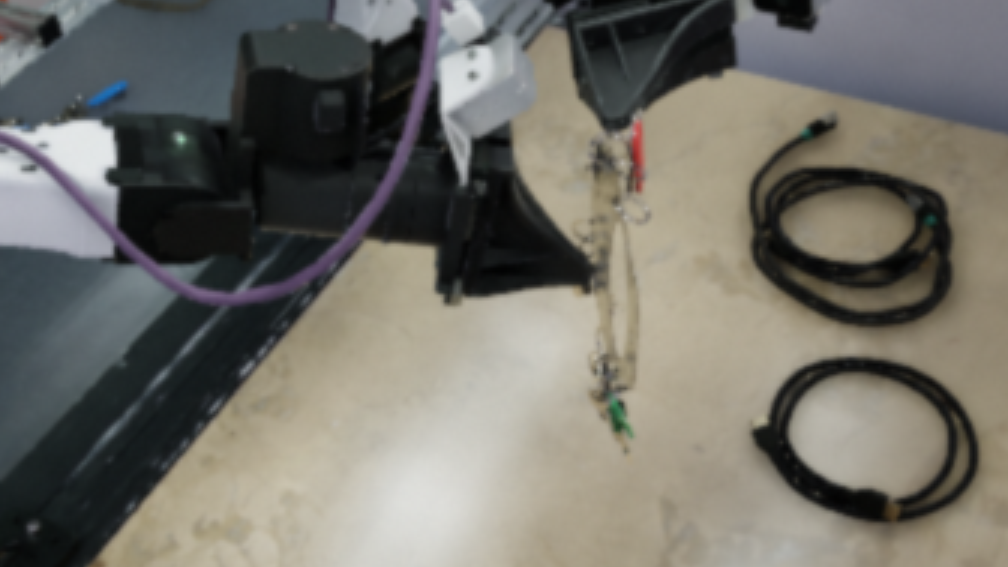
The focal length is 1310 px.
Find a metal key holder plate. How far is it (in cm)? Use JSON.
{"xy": [607, 169], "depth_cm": 77.7}
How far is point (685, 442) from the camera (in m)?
1.028
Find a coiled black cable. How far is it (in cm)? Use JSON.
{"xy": [775, 445], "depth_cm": 100.1}
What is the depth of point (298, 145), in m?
0.705
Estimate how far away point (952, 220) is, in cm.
117.3
